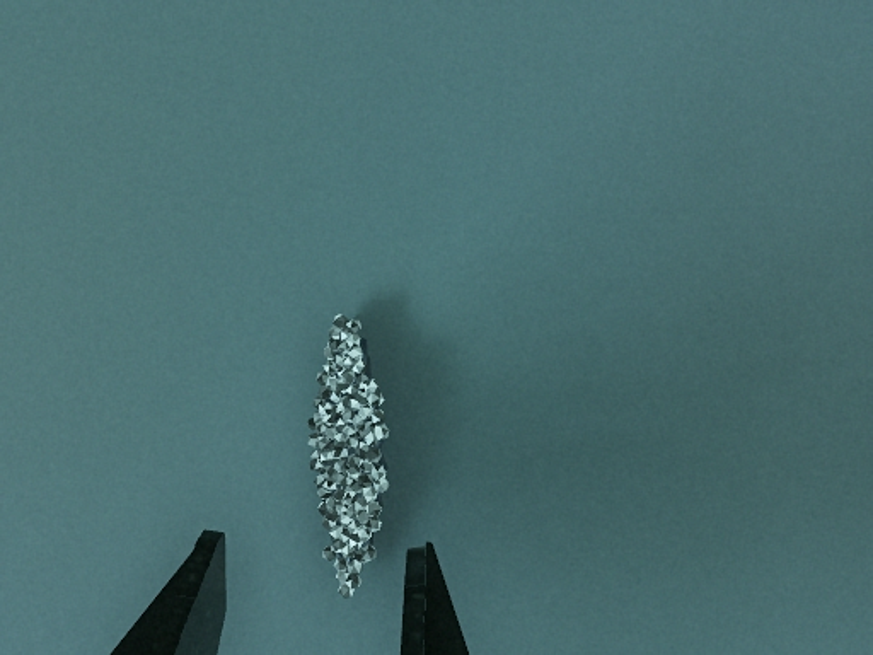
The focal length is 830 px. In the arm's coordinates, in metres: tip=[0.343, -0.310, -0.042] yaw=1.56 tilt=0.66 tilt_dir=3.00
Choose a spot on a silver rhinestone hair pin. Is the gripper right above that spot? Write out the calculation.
Silver rhinestone hair pin: at (345, 502)
Where the gripper would land: (325, 533)
Error right in the image ≈ 0.003 m
Error up in the image ≈ 0.006 m
Image right, in the arm's axes = (cos(yaw), sin(yaw)) = (cos(1.56), sin(1.56)) = (0.011, 1.000)
Image up, in the arm's axes = (-sin(yaw), cos(yaw)) = (-1.000, 0.011)
Move = error right × image right + error up × image up = 0.003 × (0.011, 1.000) + 0.006 × (-1.000, 0.011) = (-0.006, 0.003) m
Target = tip + move = (0.343, -0.310) + (-0.006, 0.003) = (0.337, -0.307) m
Length of the move = √((-0.006)² + 0.003²) = 0.007 m
Lined up (within 0.02 m)? 0.007 < 0.02, so yes
